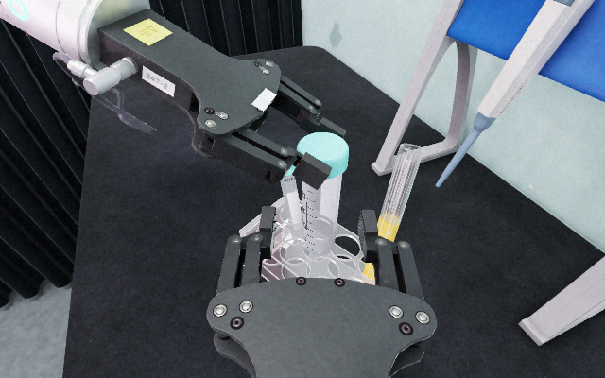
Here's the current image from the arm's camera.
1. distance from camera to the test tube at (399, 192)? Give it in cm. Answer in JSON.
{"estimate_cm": 25.3}
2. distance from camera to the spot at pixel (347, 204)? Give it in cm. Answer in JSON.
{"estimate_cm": 44.9}
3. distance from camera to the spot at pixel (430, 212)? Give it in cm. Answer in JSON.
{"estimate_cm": 43.8}
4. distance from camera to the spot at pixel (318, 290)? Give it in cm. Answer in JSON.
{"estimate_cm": 13.1}
